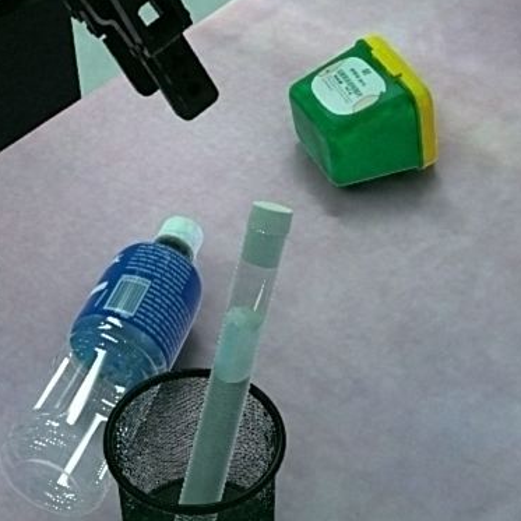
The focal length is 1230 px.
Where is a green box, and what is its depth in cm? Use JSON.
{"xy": [370, 120], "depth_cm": 83.3}
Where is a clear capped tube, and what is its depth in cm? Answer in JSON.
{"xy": [260, 256], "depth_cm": 59.1}
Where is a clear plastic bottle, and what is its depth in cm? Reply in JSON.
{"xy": [118, 340], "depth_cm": 70.1}
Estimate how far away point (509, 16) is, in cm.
100.8
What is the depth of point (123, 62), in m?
0.62
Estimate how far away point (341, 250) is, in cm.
82.6
